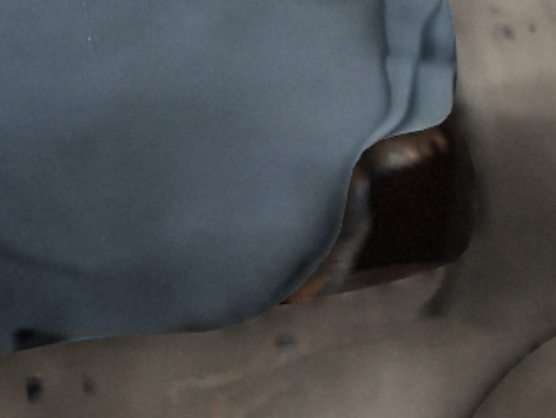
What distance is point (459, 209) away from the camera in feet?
0.367

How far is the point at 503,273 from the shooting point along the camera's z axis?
12.0 cm

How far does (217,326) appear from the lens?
9.7cm

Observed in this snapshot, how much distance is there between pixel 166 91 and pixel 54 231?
2.9cm

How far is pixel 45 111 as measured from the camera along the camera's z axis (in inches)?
3.16

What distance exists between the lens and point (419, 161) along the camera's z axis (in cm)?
10.8

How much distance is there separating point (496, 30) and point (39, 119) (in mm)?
95

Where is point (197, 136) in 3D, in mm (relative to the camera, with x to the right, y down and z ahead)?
(-12, -11, 86)

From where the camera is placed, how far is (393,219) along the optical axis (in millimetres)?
108

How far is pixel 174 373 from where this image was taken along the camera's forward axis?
0.108 metres

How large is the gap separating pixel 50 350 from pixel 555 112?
0.121 meters

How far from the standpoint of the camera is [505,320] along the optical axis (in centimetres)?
12.3

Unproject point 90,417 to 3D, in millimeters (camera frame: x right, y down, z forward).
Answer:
(-37, 44, 105)

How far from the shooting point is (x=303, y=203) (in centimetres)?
9.3

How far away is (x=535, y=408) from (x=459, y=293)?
31mm

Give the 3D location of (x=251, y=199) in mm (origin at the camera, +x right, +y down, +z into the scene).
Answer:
(-4, -1, 90)

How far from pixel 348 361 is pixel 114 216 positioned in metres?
0.059
